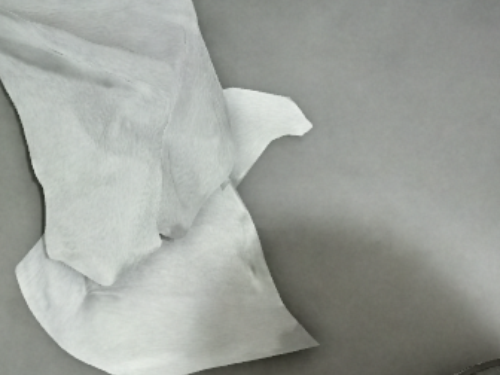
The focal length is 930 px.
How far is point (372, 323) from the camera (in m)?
0.42
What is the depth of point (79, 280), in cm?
40.9
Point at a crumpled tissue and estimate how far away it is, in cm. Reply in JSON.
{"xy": [119, 112], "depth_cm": 42.8}
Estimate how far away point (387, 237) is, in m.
0.43
